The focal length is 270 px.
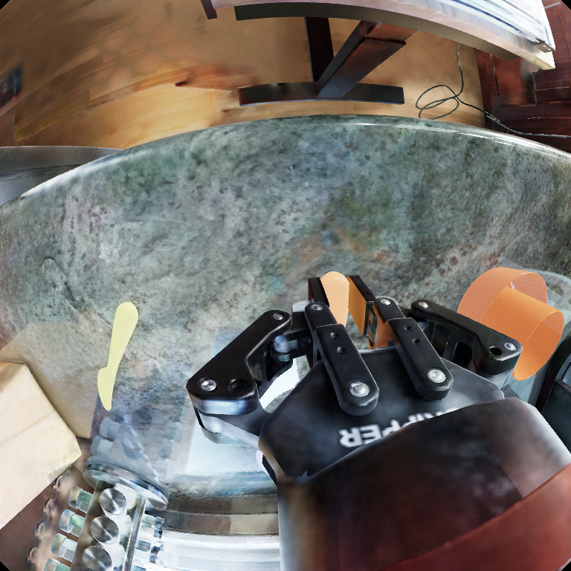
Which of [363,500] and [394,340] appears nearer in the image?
[363,500]

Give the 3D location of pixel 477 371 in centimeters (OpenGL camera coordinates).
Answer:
(7.6, -3.4, -8.6)

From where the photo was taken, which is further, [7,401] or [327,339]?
[7,401]

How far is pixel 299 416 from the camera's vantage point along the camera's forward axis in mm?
71

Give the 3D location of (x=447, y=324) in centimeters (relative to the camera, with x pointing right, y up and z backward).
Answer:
(7.2, -1.8, -10.7)

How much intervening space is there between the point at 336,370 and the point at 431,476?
0.164ft

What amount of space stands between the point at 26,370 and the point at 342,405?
40.6 centimetres

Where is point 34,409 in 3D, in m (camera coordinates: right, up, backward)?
(-0.340, -0.168, -0.232)

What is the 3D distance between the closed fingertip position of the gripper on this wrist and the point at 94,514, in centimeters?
52.4

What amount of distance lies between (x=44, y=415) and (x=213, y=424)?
382 mm

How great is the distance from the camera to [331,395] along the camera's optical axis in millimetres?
78

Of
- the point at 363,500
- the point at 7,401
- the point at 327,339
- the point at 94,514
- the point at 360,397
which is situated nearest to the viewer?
the point at 363,500

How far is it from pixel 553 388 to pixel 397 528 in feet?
1.904

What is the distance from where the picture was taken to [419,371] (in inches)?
2.95

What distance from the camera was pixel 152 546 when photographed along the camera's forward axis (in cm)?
27.5

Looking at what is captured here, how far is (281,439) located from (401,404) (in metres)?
0.037

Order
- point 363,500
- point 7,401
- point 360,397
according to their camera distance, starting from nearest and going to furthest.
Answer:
point 363,500
point 360,397
point 7,401

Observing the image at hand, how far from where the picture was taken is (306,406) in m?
0.075

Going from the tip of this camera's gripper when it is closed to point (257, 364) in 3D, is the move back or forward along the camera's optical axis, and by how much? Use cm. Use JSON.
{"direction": "back", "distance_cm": 6.8}

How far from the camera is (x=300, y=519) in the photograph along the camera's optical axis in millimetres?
38

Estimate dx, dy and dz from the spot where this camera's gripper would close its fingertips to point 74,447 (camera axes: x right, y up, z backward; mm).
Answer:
(-361, -252, -114)

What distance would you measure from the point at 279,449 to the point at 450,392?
0.182 ft

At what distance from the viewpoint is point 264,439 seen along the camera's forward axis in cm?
6.6

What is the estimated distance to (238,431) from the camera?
0.076 m

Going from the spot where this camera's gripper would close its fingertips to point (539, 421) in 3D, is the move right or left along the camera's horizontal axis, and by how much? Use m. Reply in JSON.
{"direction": "right", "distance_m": 0.022}

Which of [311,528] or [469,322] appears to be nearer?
[311,528]

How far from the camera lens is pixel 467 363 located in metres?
0.105
